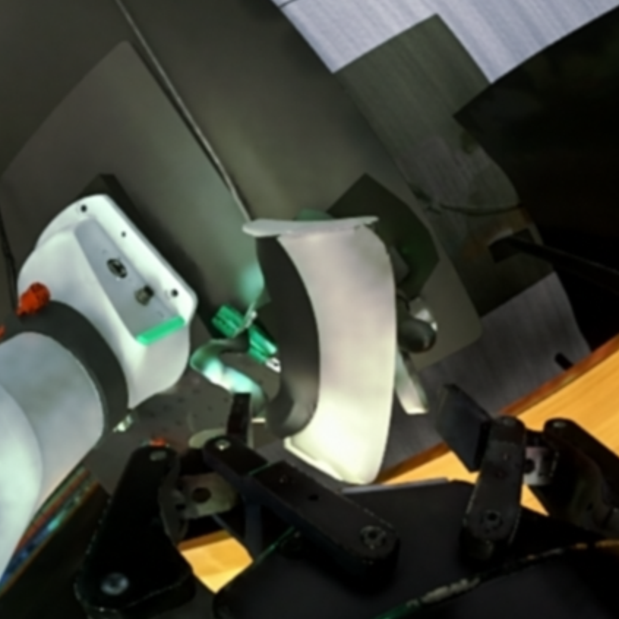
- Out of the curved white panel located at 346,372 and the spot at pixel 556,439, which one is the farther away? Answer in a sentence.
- It would be the curved white panel located at 346,372.
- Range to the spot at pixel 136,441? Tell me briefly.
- Around 496 mm.
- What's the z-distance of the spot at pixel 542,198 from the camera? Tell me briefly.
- Roughly 950 mm.
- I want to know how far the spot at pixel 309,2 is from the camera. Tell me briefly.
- 1024 mm.
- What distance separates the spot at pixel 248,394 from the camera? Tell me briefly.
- 150 mm from the camera.
